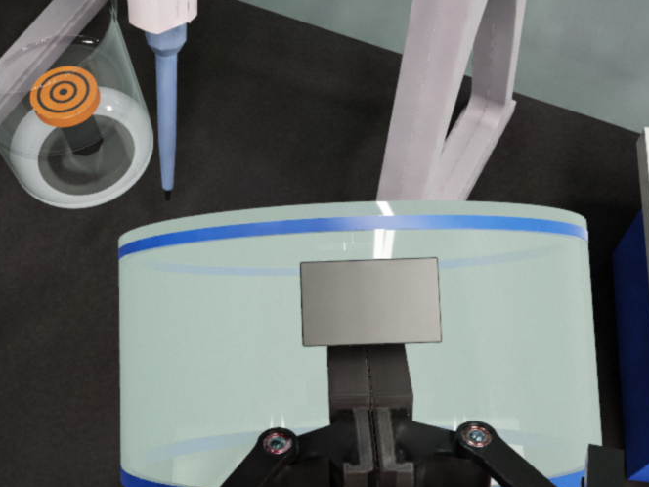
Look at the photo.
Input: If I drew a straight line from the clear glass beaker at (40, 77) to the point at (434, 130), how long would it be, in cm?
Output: 24.6 centimeters
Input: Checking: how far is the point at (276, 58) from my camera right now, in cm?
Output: 53.5 centimeters
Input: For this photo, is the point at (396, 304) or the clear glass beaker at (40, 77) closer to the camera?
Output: The point at (396, 304)
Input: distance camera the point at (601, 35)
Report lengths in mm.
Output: 837 millimeters
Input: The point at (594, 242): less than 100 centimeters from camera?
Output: Yes
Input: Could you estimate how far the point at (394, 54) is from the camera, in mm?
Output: 535 millimeters
